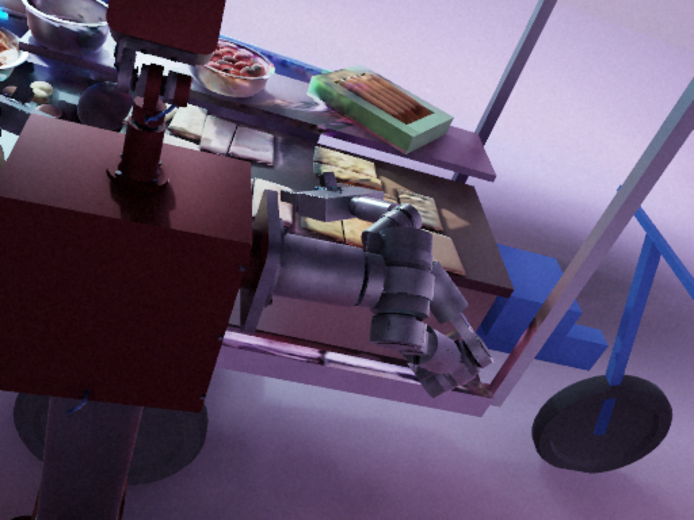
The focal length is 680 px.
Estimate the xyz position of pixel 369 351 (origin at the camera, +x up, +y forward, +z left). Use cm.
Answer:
(-24.8, 183.4, -6.1)

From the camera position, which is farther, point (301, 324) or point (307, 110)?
point (307, 110)

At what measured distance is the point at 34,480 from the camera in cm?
201.0

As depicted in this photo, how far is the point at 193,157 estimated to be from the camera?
0.829 metres

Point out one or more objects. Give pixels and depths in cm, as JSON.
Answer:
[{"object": "green rectangular tray", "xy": [426, 125], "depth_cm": 207.2}, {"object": "packet", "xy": [189, 123], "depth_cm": 177.8}]

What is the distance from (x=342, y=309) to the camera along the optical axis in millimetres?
1737

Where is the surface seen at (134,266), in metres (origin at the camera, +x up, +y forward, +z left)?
(-0.007, 0.730, 0.229)

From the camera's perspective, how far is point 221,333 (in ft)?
2.650

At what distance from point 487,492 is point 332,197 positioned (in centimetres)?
173.9

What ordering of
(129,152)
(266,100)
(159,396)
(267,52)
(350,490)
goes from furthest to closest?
1. (350,490)
2. (267,52)
3. (266,100)
4. (159,396)
5. (129,152)

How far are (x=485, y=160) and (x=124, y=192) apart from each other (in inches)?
63.59

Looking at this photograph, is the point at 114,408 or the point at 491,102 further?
the point at 491,102

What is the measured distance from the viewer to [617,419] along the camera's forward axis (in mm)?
2636

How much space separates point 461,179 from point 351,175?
69.2cm

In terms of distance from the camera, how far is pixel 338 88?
207.1 cm

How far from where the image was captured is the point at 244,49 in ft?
6.734

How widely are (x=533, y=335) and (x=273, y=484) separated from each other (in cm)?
108.0

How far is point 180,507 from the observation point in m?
2.094
